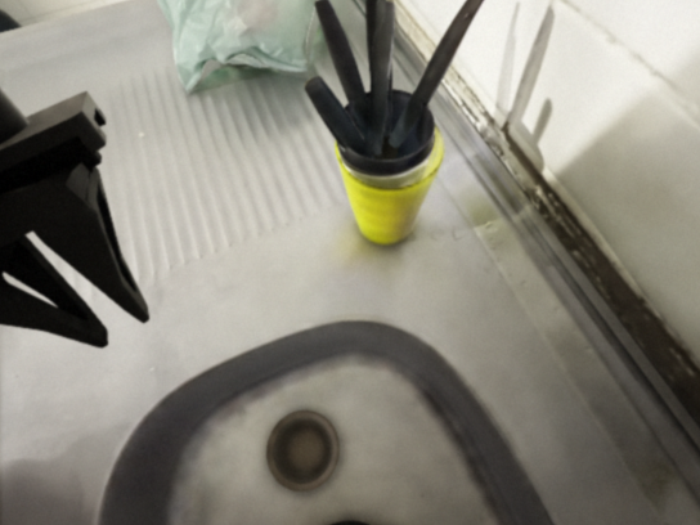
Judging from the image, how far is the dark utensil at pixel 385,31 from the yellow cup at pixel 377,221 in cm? about 13.9 cm
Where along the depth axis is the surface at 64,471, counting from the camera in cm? about 32.0 cm
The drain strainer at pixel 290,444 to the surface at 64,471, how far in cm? about 18.3 cm
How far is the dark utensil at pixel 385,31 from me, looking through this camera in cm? about 26.0 cm
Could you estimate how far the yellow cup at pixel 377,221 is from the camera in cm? about 33.6 cm
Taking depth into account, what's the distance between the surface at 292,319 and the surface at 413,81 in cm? about 29.1 cm
